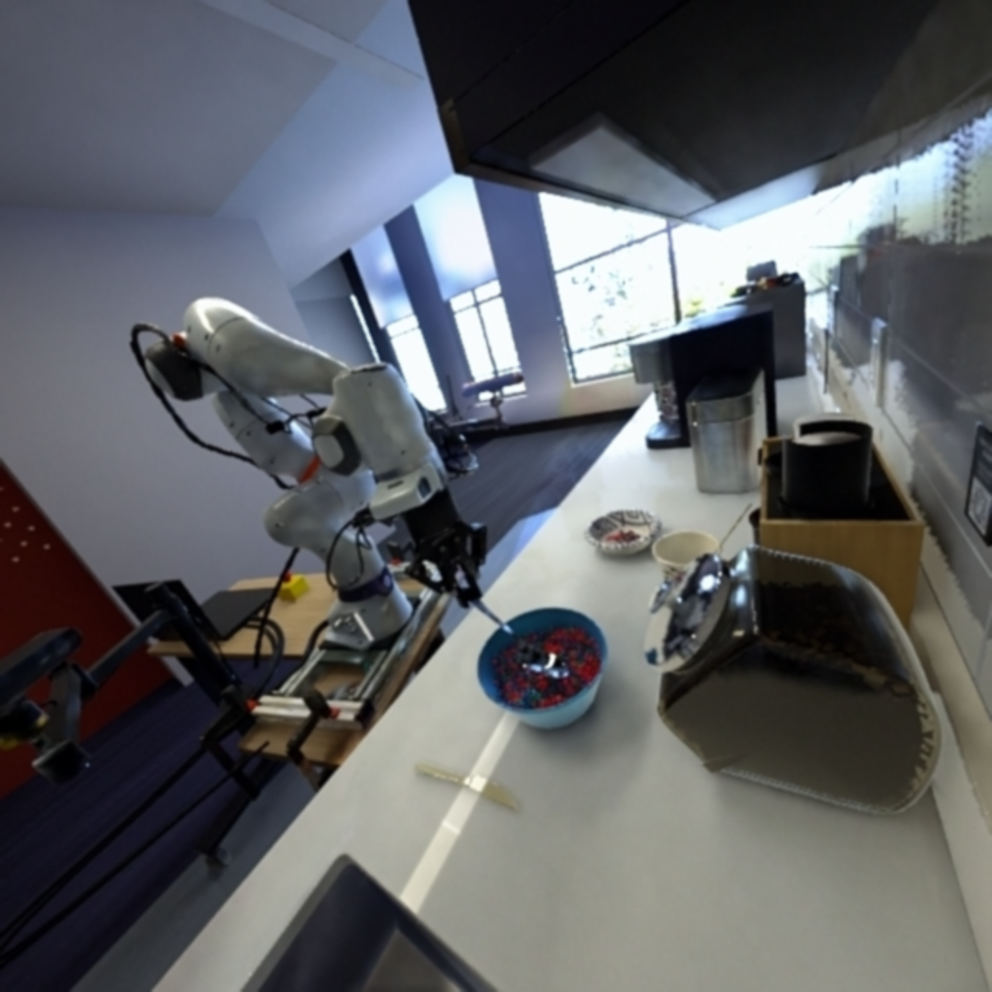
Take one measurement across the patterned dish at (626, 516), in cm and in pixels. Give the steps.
Physical size ~ 14.7 cm
Edge pixels: (584, 531), (659, 531)
Apparent size = 659 - 584 = 75 px
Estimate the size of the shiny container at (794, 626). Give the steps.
Physical size ~ 20.6 cm
Edge pixels: (781, 788), (838, 565)
Apparent size = sqrt((838 - 781)**2 + (788 - 565)**2) = 230 px
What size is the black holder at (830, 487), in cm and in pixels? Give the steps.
Physical size ~ 10.6 cm
Edge pixels: (826, 420), (826, 520)
Apparent size = 520 - 420 = 100 px
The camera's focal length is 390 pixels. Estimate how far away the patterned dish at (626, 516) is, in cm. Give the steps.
Depth = focal length * physical size / apparent size = 390 * 14.7 / 75 = 76.4 cm
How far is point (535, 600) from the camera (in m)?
0.72
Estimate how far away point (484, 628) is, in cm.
69.1
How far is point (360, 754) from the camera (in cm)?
53.3
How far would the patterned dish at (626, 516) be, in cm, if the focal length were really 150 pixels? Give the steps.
Depth = focal length * physical size / apparent size = 150 * 14.7 / 75 = 29.4 cm
